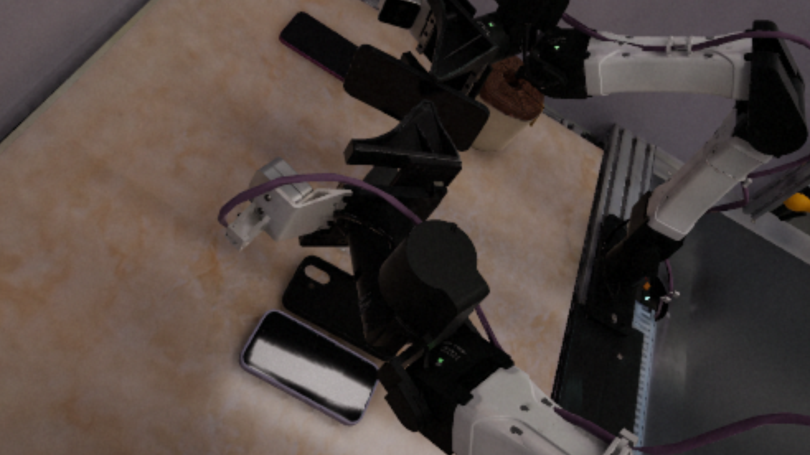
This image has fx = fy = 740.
the black phone seen at x=335, y=381 real-world length (meters):
0.145
grip width for the black phone seen at x=335, y=381 (meters):
0.067
camera-to-black phone seen at x=335, y=381 distance (meters):
0.827
